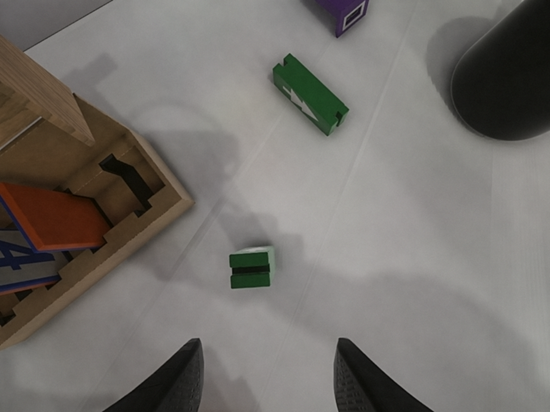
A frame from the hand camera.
### Give me the side offset to the green block @ (248, 260), measured from the fingertips. [centimeters] Return JSON. Positive means left.
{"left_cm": 1.3}

### Figure out whether the spot at (405, 302) lies left or right of the hand. Return JSON.
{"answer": "right"}

### how much do we translate the arm in the plane perpendicular to the gripper's axis to target the spot at (128, 36)
[centimeters] Return JSON. Count left and down as positive.
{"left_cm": 13.9, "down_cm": -21.1}

### If the gripper moves 3 centimetres in the direction it points, is it still short of the green block @ (248, 260), or not? Return JSON.
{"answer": true}

### Aligning with the spot at (78, 78). Lateral correction? Vertical correction (centimeters)? Return JSON. Use signs: + is left and down.
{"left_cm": 18.6, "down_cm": -16.9}

### Report the distance the spot at (128, 36) lies ahead of the fingertips along the gripper's heading. [centimeters] Return JSON.
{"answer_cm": 16.9}

